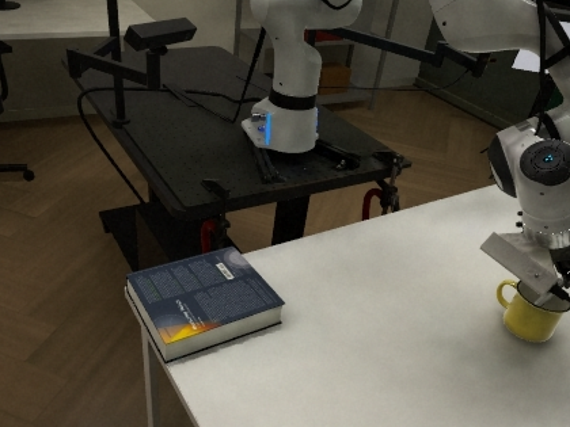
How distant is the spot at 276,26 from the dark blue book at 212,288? 590 mm
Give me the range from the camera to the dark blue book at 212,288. 937 mm
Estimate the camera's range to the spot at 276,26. 1129 mm
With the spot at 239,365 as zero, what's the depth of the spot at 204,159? 425 mm
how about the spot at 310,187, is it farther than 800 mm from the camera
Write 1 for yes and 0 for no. 1
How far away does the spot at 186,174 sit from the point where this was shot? 1194 mm
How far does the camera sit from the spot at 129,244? 2085 mm
